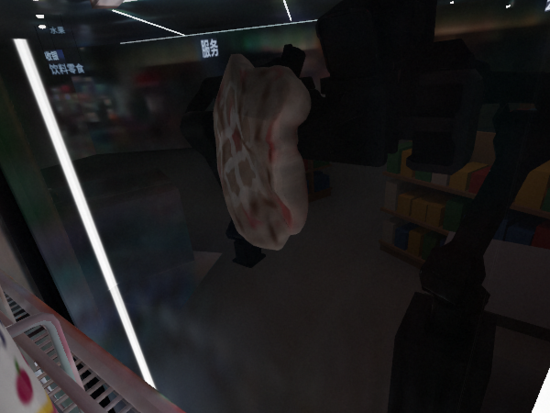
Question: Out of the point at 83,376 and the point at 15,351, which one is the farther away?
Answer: The point at 83,376

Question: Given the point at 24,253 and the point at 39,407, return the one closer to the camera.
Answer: The point at 39,407

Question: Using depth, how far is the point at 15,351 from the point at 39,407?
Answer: 1.6 centimetres

